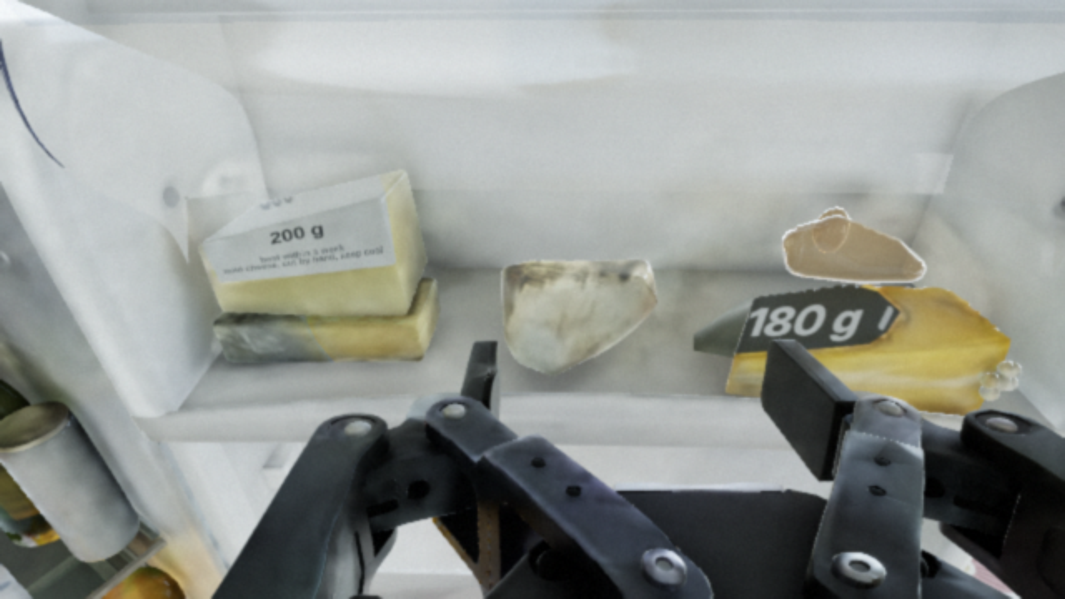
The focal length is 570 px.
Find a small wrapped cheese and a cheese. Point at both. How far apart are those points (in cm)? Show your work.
Small wrapped cheese: pixel (546, 328), depth ≈ 22.0 cm
Cheese: pixel (358, 345), depth ≈ 23.0 cm
Offset in the image plane ≈ 7.7 cm
Depth offset = 23.0 - 22.0 = 1.0 cm
Straight-line distance = √(offset in the image plane² + depth offset²) = √(7.7² + 1.0²) = 7.8 cm
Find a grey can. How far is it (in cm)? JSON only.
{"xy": [64, 450], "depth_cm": 47.2}
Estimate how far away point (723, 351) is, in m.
0.216
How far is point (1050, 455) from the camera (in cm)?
10.1
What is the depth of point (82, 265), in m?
0.177
